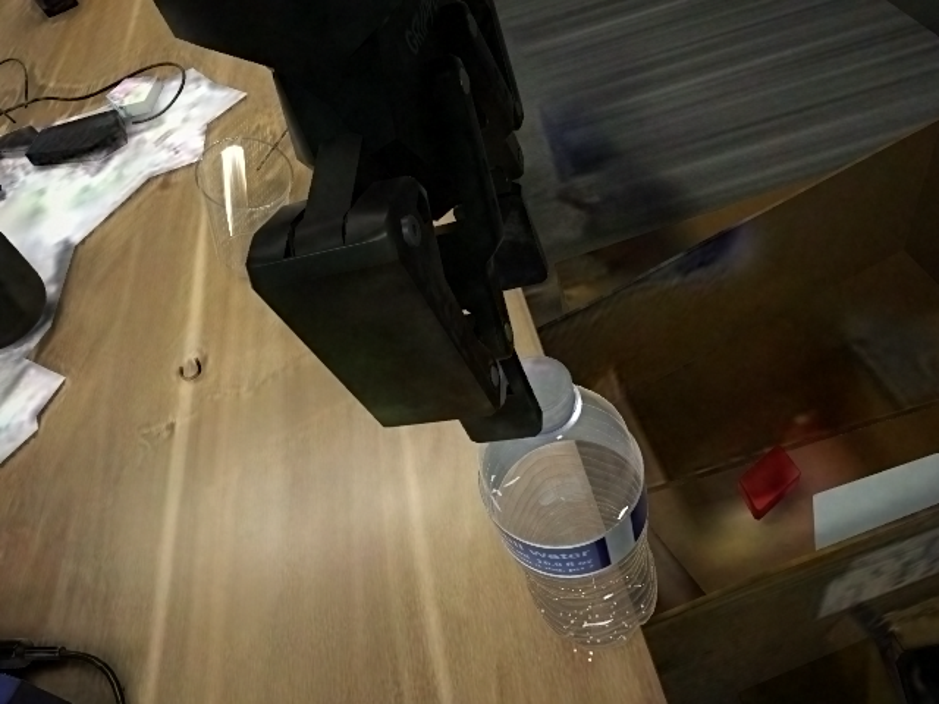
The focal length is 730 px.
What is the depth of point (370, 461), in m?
0.501
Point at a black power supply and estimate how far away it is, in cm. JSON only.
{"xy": [69, 141], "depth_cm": 88.2}
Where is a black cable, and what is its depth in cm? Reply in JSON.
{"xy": [15, 651], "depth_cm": 44.5}
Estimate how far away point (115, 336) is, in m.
0.652
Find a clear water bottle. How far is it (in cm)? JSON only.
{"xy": [583, 559], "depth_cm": 28.8}
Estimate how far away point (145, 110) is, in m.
0.927
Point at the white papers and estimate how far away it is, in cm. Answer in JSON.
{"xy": [165, 138], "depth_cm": 87.5}
